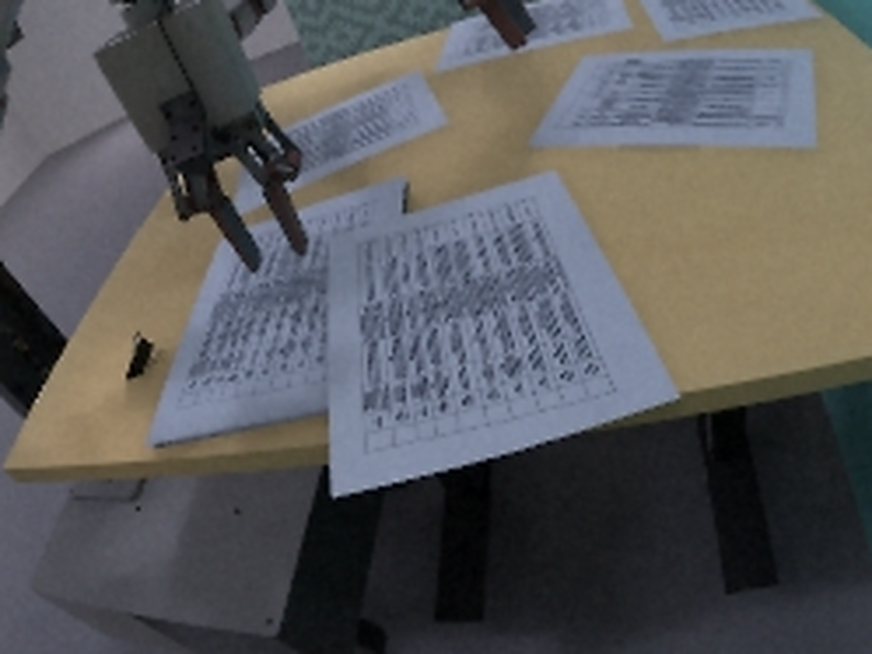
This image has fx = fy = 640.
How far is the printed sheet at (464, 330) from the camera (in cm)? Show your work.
Physical size: about 21.4 cm
Endpoints: (329, 371), (619, 285)
Size in pixels = sqrt((619 - 329)^2 + (371 - 285)^2) = 302 px
Distance = focal length * physical size / size in pixels = 640 * 21.4 / 302 = 45.4 cm
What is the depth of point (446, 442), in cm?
38.3
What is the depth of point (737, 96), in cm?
58.3
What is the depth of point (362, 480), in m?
0.374
